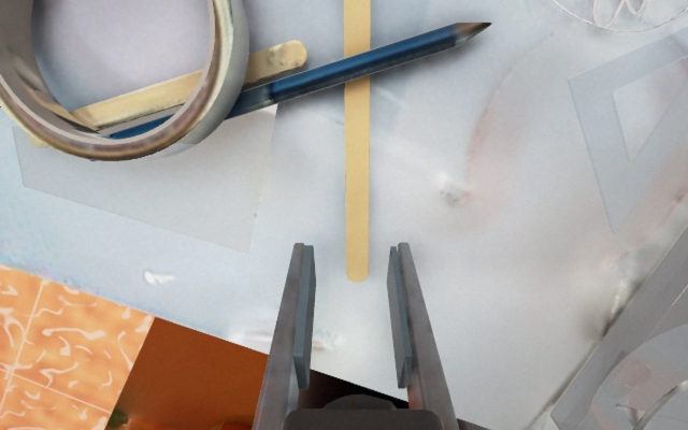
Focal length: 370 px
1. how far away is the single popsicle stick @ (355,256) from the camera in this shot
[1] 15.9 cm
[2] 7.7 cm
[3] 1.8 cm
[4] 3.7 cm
[1] 15.9 cm
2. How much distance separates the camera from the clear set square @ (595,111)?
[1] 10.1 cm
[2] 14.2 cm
[2] 14.2 cm
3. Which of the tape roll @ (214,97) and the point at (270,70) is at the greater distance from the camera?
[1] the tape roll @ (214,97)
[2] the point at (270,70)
[2] the point at (270,70)
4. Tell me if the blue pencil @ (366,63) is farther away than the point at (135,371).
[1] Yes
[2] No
[2] No
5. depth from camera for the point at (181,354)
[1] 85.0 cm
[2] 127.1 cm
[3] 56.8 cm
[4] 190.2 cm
[3] 56.8 cm
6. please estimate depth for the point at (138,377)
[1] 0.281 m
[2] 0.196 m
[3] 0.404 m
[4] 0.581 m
[4] 0.581 m
